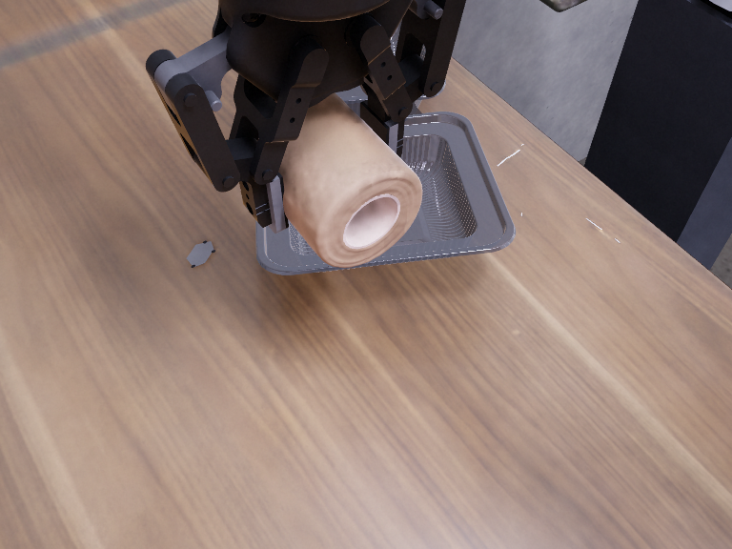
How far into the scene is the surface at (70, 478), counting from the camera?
Around 40 cm

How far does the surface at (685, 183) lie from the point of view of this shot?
Around 77 cm

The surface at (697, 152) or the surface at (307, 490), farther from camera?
The surface at (697, 152)

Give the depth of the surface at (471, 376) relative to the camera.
Around 44 cm

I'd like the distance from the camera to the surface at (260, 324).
Around 46 cm

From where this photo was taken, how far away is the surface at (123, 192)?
Around 53 cm

